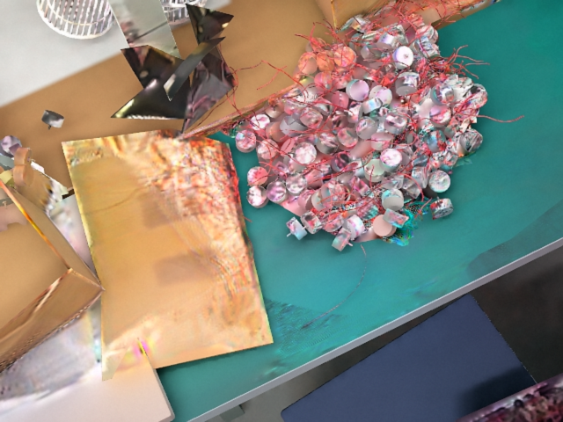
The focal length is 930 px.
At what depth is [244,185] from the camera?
43.13 inches

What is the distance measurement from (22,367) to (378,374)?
62.4 cm

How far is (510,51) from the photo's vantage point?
113.0 centimetres

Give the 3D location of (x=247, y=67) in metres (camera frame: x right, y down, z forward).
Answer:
(-0.041, -0.174, 1.129)

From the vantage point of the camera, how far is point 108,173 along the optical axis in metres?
1.08

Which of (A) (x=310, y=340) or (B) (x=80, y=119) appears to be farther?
(B) (x=80, y=119)

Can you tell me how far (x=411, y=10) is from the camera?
1.14 m

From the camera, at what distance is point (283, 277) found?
104.8 centimetres

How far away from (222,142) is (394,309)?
285 millimetres

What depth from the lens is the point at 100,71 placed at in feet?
3.76

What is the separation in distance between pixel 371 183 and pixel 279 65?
0.19 metres

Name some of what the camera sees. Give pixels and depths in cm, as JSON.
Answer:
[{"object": "white slatted container", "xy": [40, 6], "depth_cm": 112.7}, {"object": "small silvery cylinder", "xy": [439, 90], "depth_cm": 104.0}]

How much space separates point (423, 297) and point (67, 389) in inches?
15.71

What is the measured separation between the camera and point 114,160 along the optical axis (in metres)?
1.09

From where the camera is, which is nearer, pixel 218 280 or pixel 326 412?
pixel 218 280

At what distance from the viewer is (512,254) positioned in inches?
40.69

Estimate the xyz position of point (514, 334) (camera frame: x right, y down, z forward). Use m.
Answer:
(0.437, 0.232, 1.748)

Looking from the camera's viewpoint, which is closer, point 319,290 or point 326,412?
point 319,290
